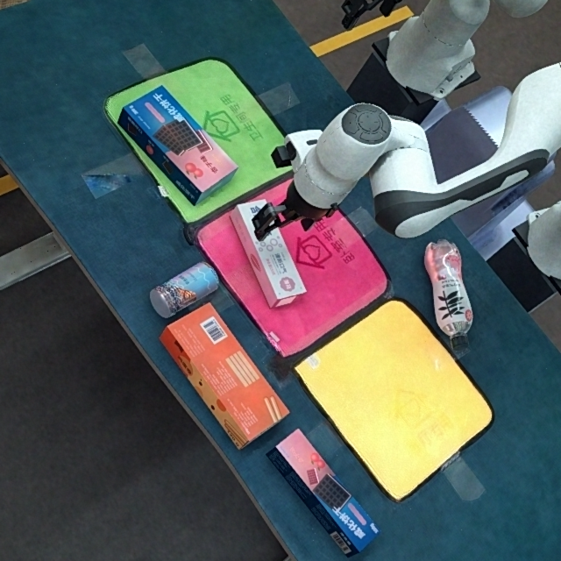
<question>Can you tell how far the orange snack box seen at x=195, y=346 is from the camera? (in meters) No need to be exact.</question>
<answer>about 1.5 m</answer>
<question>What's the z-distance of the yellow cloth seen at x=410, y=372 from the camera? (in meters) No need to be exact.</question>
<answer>about 1.7 m</answer>
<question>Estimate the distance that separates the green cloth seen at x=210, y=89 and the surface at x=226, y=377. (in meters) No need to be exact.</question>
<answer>about 0.6 m</answer>
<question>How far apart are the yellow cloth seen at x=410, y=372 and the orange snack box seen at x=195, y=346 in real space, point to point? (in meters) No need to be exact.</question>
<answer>about 0.4 m</answer>
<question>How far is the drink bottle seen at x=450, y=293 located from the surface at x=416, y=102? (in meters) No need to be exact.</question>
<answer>about 0.5 m</answer>
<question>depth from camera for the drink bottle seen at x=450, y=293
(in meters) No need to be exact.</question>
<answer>about 1.7 m</answer>
